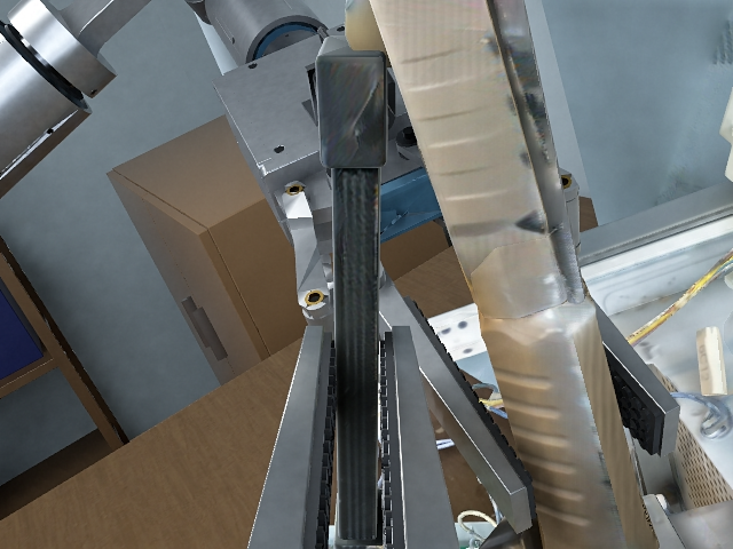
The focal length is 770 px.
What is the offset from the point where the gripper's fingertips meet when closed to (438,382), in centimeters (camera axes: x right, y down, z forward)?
(2.2, 0.6, 1.8)

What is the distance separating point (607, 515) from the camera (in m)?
0.20

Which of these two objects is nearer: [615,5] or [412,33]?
[412,33]

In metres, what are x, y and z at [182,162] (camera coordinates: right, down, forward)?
(-0.440, -0.268, 1.834)

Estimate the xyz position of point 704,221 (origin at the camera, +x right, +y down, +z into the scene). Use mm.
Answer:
(160, -25, 362)

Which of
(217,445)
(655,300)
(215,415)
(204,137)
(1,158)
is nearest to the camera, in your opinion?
(655,300)

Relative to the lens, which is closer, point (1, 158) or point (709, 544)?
point (709, 544)

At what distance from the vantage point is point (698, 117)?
0.76 metres

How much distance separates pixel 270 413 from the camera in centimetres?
90.6

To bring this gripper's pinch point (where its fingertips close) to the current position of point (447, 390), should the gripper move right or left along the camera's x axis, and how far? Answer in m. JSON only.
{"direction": "right", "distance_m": 0.024}

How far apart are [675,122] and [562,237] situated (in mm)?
690

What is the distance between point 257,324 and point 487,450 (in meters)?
1.24

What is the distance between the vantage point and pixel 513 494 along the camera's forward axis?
0.604 ft

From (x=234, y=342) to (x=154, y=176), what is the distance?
1.568ft

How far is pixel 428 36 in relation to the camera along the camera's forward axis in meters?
0.14

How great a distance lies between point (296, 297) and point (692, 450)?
3.667 ft

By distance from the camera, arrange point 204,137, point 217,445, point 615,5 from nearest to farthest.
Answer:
1. point 615,5
2. point 217,445
3. point 204,137

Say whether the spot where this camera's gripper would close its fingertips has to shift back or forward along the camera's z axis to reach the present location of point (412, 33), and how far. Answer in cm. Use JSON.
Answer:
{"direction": "back", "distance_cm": 4.7}

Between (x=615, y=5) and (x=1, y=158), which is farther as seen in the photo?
(x=615, y=5)

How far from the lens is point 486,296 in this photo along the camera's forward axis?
17.6cm

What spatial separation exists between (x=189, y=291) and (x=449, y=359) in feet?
5.49

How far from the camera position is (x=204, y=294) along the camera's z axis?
1.64m

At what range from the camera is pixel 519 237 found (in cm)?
16.6

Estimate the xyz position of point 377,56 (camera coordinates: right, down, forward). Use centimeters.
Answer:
(0.2, -4.3, 15.1)

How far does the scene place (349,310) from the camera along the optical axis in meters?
0.18

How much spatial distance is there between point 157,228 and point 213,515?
3.517 ft

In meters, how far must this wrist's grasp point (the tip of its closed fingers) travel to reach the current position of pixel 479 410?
0.04
